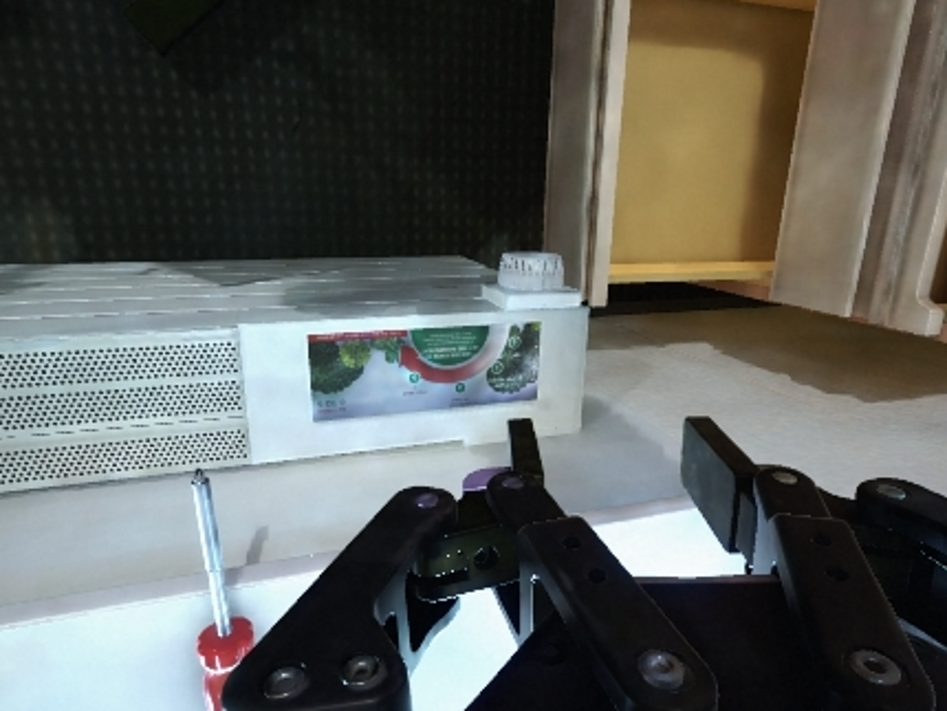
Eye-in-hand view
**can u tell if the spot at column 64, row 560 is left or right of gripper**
Left

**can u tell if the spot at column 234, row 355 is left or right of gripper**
Left

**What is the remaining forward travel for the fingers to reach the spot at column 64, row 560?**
Approx. 14.2 cm

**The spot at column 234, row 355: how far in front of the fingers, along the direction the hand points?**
Approx. 26.4 cm

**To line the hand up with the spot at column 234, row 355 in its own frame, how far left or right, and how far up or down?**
Left by 23.7 cm, down by 5.2 cm

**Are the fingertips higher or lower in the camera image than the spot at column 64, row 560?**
Higher

